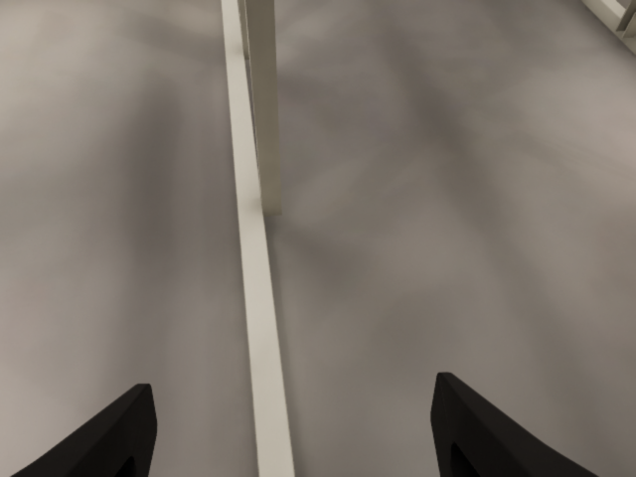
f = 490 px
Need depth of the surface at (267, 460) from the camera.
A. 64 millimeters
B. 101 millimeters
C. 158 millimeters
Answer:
C
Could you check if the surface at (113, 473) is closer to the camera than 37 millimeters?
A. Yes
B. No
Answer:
B
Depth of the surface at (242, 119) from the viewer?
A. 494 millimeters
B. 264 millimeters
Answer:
B
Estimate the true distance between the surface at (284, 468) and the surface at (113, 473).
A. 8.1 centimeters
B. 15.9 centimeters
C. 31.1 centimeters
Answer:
A
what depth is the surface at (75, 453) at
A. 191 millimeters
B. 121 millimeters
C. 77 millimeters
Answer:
C
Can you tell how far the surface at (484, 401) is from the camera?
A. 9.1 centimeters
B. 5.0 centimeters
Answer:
A
